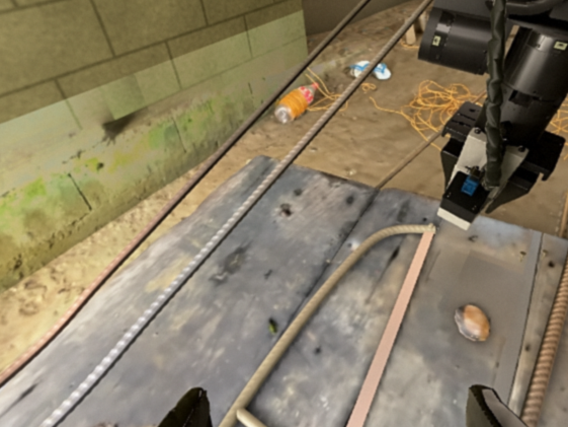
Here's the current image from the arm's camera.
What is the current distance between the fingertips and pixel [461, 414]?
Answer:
0.326 m
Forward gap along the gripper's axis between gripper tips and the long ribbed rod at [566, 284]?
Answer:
0.280 m
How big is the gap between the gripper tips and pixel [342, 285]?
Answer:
0.385 m
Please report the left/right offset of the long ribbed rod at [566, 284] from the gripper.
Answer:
right: 0.281 m
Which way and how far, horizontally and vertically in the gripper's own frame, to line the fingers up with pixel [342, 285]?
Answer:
right: 0.033 m, down: 0.219 m
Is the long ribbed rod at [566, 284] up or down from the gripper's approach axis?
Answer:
down
